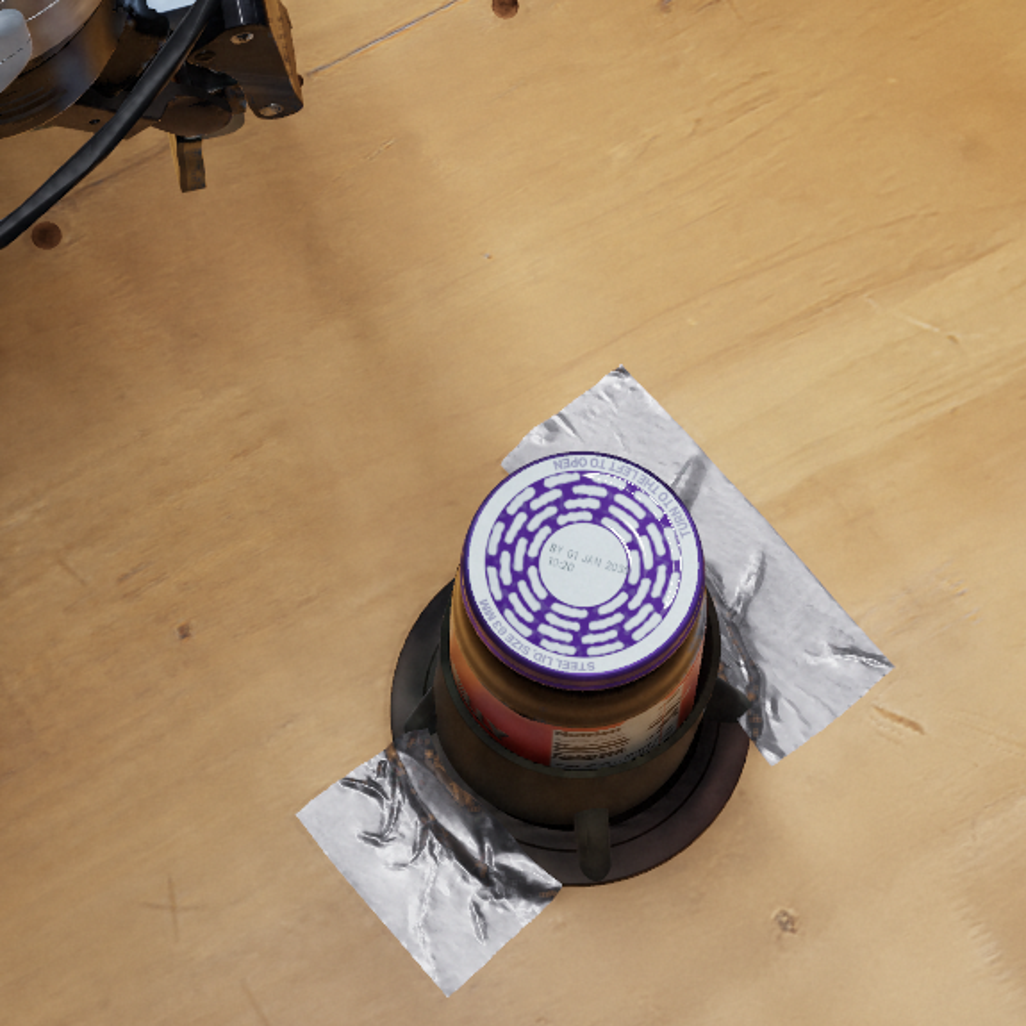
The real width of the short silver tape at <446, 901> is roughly 0.04 m.
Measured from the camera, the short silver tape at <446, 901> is 1.56 m away.
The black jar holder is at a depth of 1.57 m.
